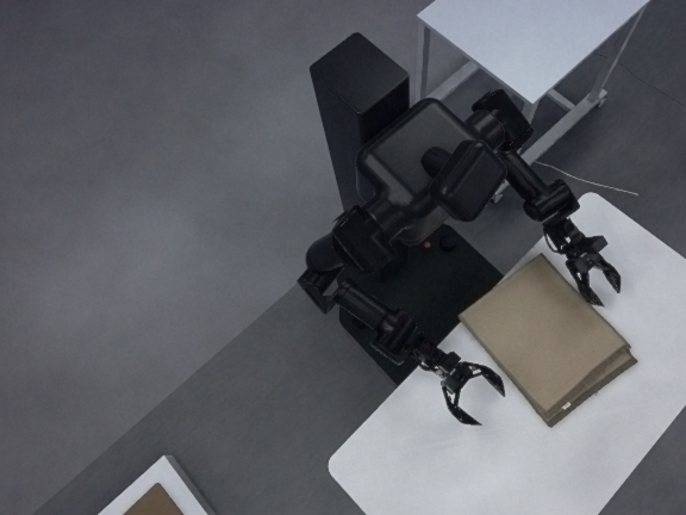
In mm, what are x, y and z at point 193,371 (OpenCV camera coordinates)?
(-660, 503, 2475)

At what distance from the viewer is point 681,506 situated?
82.54 inches

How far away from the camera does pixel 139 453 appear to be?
2.370 m

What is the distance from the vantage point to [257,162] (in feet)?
9.297

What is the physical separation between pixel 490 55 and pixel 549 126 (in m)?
0.872

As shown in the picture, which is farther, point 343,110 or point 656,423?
point 656,423

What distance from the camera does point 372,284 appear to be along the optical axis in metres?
2.212

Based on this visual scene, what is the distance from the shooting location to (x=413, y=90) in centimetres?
290.8

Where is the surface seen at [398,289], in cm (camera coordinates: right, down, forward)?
(22.0, 12.6, 219.3)

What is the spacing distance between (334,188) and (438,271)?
79.2 cm

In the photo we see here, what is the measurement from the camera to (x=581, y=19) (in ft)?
6.775

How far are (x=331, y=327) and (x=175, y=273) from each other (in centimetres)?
79.5

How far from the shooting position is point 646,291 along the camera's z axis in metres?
1.620

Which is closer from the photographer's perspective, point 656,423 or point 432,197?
point 432,197

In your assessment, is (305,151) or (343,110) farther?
(305,151)

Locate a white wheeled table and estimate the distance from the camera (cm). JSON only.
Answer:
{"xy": [500, 32], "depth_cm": 207.6}

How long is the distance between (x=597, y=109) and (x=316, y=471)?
220.9 centimetres

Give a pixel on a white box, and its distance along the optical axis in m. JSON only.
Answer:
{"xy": [173, 483], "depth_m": 2.222}

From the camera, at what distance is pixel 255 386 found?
7.953 feet
